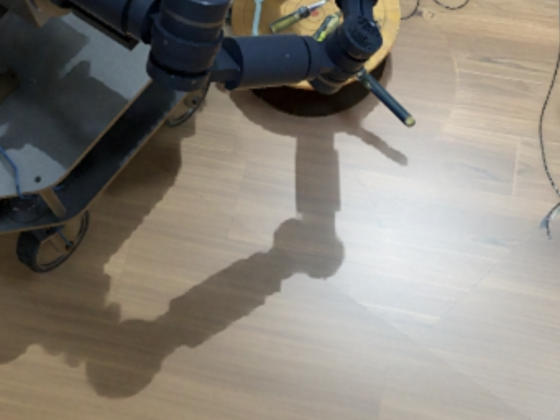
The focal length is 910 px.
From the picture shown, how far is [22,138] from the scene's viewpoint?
153.4cm

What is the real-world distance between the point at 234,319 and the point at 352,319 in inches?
9.22

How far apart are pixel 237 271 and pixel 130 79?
1.594ft

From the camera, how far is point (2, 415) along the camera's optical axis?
5.801 feet

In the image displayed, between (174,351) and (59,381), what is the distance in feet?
0.756

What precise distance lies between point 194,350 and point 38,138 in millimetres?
534

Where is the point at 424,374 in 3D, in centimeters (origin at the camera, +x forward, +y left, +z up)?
(175.4, -27.6, -31.5)

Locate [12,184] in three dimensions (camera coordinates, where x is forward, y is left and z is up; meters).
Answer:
(1.502, 0.444, 0.042)

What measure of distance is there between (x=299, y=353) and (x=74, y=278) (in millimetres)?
488

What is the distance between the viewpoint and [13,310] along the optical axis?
184.9 cm

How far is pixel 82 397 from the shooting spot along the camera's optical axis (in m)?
1.773

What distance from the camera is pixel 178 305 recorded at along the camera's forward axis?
1834 millimetres

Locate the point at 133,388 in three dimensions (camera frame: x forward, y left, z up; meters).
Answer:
(1.775, 0.283, -0.345)

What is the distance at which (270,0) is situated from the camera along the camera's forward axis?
6.316ft

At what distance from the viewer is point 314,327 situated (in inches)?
70.93

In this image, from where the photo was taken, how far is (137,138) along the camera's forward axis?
168.3 centimetres

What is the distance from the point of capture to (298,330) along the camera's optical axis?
70.90 inches

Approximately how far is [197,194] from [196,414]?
458 millimetres
